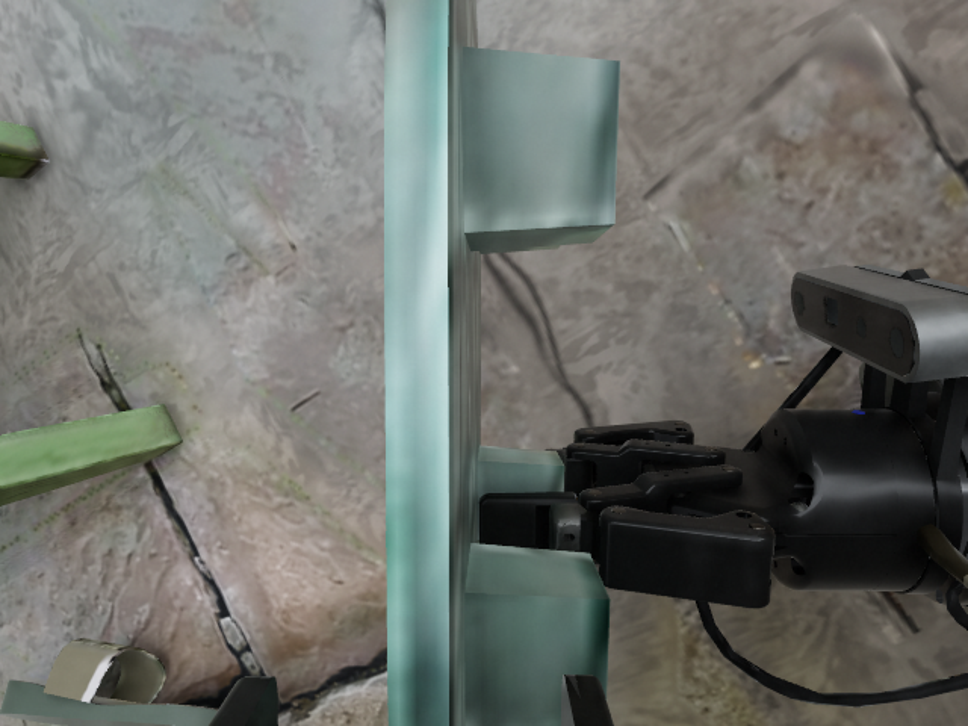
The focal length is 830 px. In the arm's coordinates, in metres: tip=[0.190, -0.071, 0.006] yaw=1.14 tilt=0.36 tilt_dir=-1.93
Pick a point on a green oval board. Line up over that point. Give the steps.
Green oval board: at (502, 637)
Spot straight below the gripper: (461, 672)
Error right in the image ≈ 0.001 m
Error up in the image ≈ -0.002 m
Image right, in the arm's axes = (cos(yaw), sin(yaw)) = (cos(1.14), sin(1.14)) = (0.418, 0.909)
Image up, in the arm's axes = (-sin(yaw), cos(yaw)) = (-0.909, 0.418)
Move = error right · image right + error up · image up = 0.001 · (0.418, 0.909) + (-0.002) · (-0.909, 0.418) = (0.002, 0.000) m
Target = tip + move = (0.190, -0.071) + (0.002, 0.000) = (0.192, -0.071) m
Length of the move = √(0.002² + 0.000²) = 0.002 m
Lined up before the move (within 0.02 m)? 0.002 < 0.02, so yes
